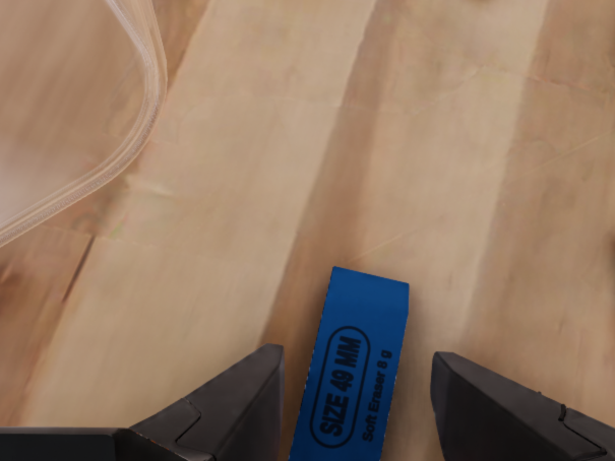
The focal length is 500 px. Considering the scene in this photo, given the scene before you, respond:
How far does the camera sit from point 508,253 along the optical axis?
4.87 inches

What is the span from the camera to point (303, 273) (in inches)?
4.84

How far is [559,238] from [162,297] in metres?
0.101

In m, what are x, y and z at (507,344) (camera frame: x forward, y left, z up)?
(0.118, -0.049, -0.028)

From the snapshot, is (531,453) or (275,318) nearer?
(531,453)

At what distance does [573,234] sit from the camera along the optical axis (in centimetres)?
12.5

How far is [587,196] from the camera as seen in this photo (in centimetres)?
12.7

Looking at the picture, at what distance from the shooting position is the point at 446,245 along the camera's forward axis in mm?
124

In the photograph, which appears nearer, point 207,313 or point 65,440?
point 65,440

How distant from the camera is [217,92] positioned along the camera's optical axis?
134mm

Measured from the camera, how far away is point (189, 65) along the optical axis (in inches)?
5.36

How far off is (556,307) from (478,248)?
0.024m

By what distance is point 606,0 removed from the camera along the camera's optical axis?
0.141 meters

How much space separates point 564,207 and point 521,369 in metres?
0.043

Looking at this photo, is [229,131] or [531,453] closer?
[531,453]

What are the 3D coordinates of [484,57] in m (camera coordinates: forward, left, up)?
(0.137, -0.049, 0.048)

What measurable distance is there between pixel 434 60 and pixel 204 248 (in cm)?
8.0
